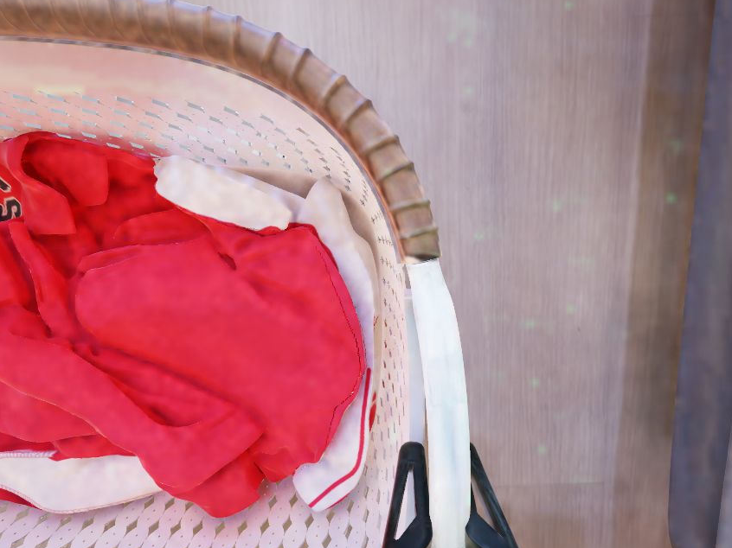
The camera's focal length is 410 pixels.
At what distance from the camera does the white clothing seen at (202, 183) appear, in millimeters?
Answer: 194
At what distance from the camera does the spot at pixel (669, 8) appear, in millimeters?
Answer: 239
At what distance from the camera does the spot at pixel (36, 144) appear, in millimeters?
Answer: 200
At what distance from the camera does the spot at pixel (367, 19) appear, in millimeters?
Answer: 248
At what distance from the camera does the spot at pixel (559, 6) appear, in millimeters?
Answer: 242
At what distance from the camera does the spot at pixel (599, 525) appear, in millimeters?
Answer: 291
